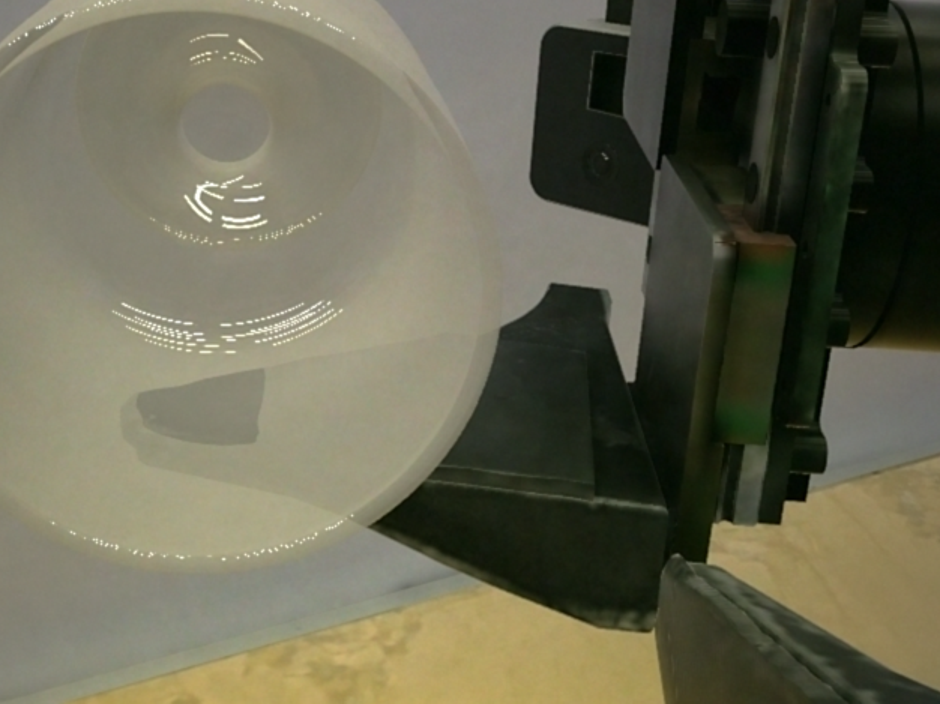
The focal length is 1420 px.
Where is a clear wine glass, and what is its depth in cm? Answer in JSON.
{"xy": [195, 290], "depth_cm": 22.8}
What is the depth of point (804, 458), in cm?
20.4
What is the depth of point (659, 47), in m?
0.239
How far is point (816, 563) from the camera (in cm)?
74.8
